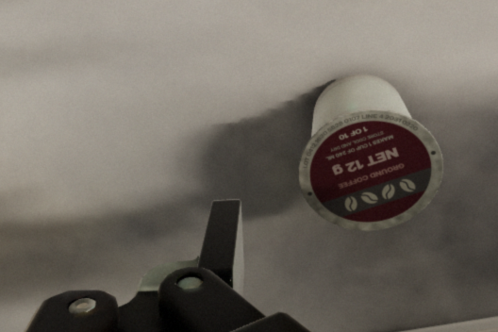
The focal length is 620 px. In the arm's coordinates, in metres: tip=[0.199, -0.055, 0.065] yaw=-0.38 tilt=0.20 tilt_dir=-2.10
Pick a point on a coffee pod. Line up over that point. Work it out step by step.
Coffee pod: at (372, 147)
Spot straight below the gripper: (366, 131)
Gap right in the picture ≈ 0.003 m
Gap up in the picture ≈ -0.007 m
Picture right, in the arm's axes = (cos(yaw), sin(yaw)) = (cos(-0.38), sin(-0.38)) = (0.929, -0.371)
Picture up, in the arm's axes = (-sin(yaw), cos(yaw)) = (0.371, 0.929)
Move = gap right * picture right + gap up * picture up = 0.003 * (0.929, -0.371) + (-0.007) * (0.371, 0.929) = (0.000, -0.008) m
Goal = tip + move = (0.199, -0.055) + (0.000, -0.008) = (0.199, -0.063) m
Distance to move = sqrt(0.000^2 + (-0.008)^2) = 0.008 m
Lined up already (within 0.02 m)? 0.008 < 0.02, so yes
